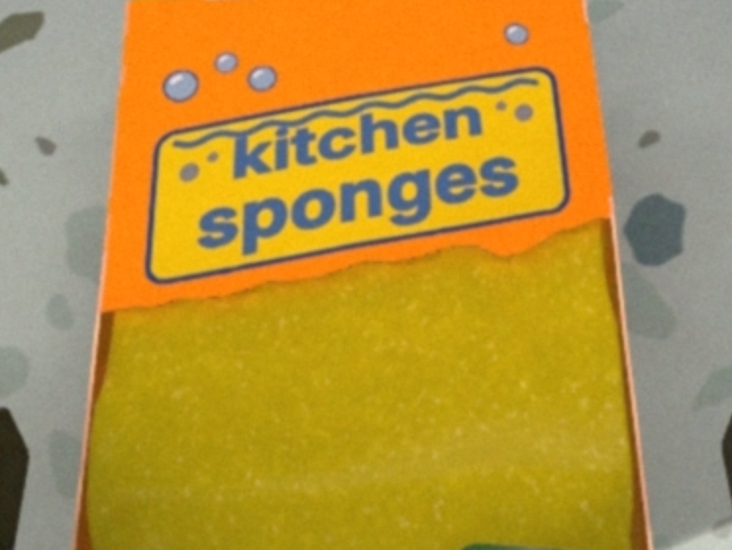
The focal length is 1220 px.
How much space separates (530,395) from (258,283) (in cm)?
3.9

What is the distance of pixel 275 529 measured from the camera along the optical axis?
15.2 cm

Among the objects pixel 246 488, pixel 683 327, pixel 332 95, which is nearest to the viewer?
pixel 246 488

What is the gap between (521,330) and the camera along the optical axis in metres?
0.16

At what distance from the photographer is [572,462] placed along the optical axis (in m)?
0.15

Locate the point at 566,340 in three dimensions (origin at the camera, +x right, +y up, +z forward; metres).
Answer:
(0.026, -0.009, 0.160)

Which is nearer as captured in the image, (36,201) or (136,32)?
(136,32)

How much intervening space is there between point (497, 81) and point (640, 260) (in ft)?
0.25

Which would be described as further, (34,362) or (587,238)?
(34,362)

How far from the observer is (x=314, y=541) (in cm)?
15.2

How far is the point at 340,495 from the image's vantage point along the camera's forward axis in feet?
0.50

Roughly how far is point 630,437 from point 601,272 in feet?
0.07

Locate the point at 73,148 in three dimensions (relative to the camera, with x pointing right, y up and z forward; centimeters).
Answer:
(-6.1, 2.6, 25.4)

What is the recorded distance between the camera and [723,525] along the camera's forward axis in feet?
0.71

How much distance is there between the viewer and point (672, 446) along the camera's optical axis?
0.731ft

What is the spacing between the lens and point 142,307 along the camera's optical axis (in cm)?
16.6

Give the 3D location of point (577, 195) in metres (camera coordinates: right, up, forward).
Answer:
(0.029, 0.011, 0.168)

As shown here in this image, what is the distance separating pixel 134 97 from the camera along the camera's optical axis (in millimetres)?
178

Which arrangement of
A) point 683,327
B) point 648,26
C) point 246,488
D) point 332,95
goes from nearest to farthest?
point 246,488, point 332,95, point 683,327, point 648,26

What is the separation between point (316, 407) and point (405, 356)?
0.52 inches

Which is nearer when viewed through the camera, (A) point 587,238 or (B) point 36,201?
(A) point 587,238

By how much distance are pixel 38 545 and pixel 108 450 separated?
74mm

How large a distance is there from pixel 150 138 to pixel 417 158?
0.04 m
